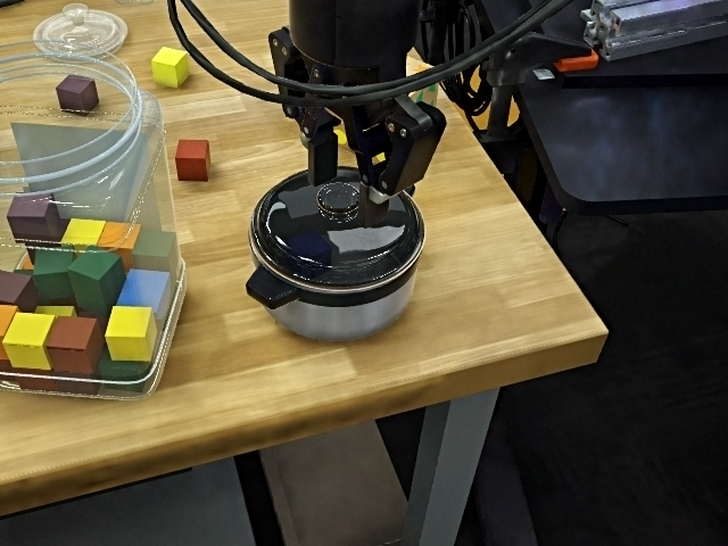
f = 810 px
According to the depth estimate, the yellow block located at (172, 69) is 78 cm from the camera.
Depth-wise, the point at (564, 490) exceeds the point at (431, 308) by 73 cm.
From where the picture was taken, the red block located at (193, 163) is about 68 cm away.
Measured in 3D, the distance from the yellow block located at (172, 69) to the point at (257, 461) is 76 cm.
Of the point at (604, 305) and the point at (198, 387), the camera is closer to the point at (198, 387).
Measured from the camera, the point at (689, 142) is 70 cm away.
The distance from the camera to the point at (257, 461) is 135 cm.
